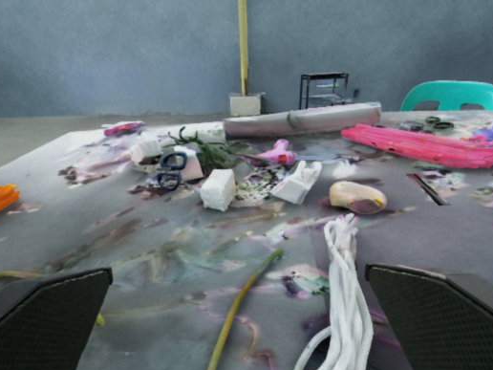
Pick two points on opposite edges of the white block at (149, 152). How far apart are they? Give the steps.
True size ≈ 7.7 cm
Edges: (130, 152), (163, 152)
Size in pixels = 163 − 130 = 33 px
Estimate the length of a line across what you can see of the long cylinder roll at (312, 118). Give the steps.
True size ≈ 41.1 cm
Edges: (222, 129), (381, 111)
Size in pixels = √((381 − 222)² + (129 − 111)²) = 160 px
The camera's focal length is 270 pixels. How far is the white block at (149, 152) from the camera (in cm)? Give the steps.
Depth = focal length × true size / size in pixels = 270 × 7.7 / 33 = 63.0 cm
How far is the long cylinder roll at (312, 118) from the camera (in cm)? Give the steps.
Depth = focal length × true size / size in pixels = 270 × 41.1 / 160 = 69.4 cm
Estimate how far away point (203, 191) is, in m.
0.437
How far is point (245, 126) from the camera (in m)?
0.717
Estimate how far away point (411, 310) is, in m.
0.064
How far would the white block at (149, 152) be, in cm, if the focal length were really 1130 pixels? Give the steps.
Depth = focal length × true size / size in pixels = 1130 × 7.7 / 33 = 263.7 cm
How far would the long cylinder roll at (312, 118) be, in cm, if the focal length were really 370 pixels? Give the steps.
Depth = focal length × true size / size in pixels = 370 × 41.1 / 160 = 95.0 cm
